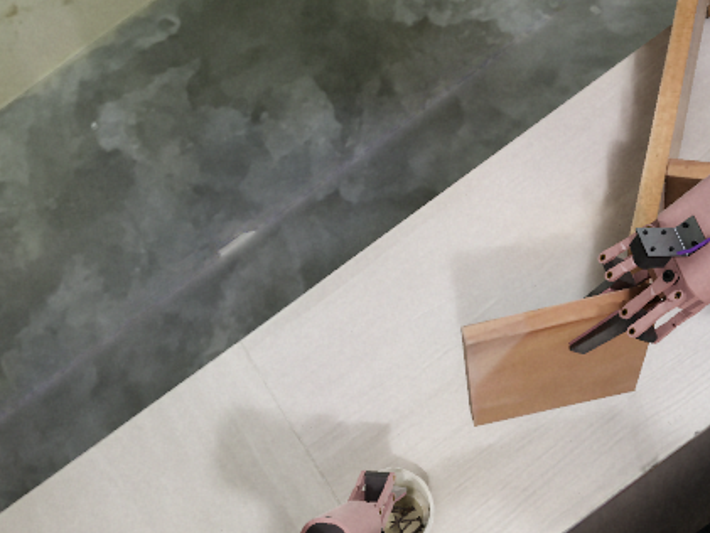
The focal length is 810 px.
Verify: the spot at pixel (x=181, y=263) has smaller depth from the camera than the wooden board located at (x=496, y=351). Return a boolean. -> false
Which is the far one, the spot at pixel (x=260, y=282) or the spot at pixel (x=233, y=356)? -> spot at pixel (x=260, y=282)
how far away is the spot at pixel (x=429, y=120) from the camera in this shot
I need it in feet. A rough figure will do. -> 8
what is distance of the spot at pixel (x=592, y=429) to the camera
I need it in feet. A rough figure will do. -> 3
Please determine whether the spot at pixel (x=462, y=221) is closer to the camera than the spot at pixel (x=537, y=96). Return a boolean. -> true
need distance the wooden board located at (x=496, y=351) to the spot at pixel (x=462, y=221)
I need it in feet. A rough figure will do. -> 1
